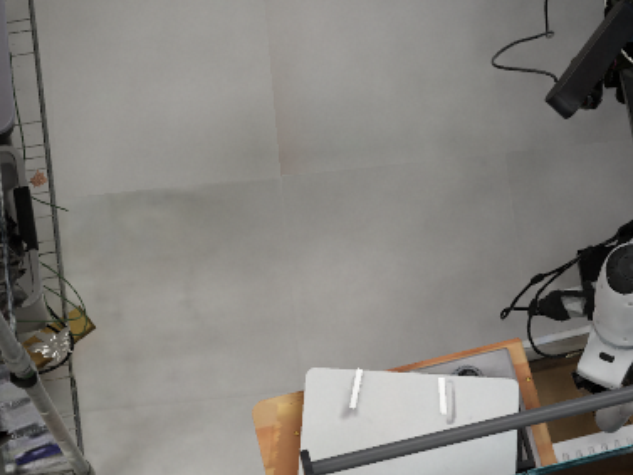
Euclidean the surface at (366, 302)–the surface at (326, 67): 0.5 m
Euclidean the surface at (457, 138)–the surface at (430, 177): 0.1 m
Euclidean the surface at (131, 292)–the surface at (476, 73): 0.7 m
